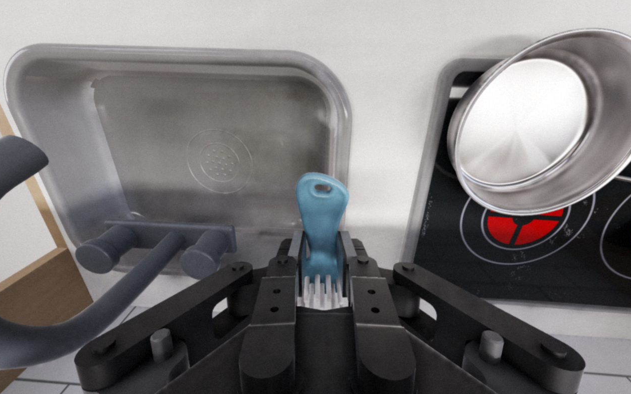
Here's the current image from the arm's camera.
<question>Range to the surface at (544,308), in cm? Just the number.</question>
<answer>23.6</answer>
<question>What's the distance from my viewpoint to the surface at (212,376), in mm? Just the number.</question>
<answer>61</answer>
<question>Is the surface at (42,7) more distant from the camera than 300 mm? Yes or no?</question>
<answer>no</answer>
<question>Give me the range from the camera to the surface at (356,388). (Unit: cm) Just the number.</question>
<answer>5.6</answer>
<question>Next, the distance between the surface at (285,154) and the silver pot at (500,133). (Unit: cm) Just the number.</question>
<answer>16.7</answer>
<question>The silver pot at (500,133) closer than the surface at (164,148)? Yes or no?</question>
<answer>yes</answer>
